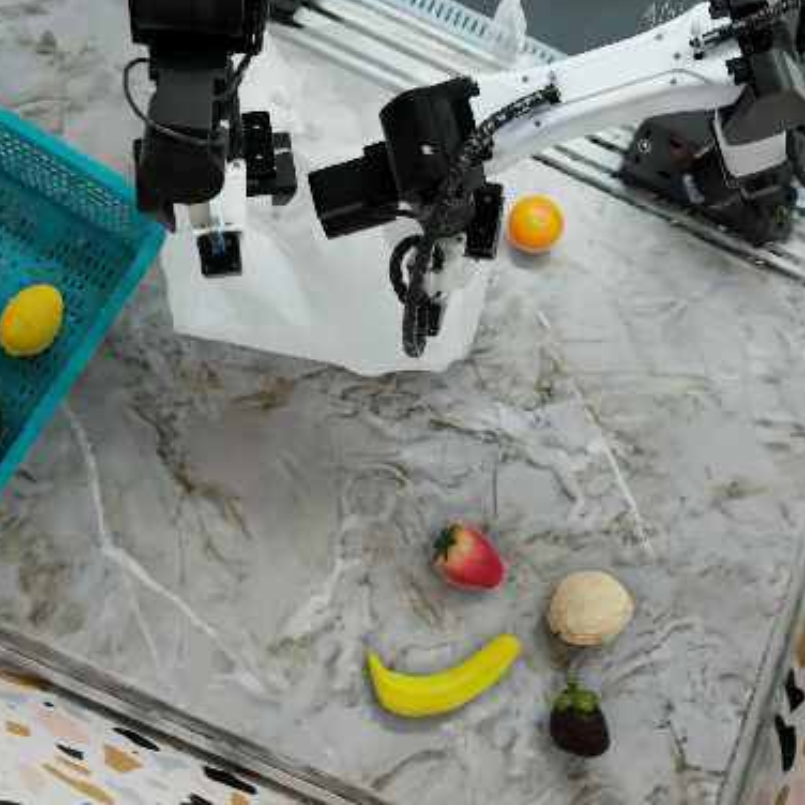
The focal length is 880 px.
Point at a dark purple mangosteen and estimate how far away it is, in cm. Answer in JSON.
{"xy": [581, 718], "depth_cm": 86.1}
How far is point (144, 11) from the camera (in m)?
0.55
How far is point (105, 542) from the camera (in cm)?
89.1
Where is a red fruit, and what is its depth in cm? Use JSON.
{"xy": [474, 568], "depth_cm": 88.1}
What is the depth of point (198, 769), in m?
0.86
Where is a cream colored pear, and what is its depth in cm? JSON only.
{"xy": [604, 611], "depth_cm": 87.4}
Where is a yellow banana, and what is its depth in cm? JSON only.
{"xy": [497, 658], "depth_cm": 89.0}
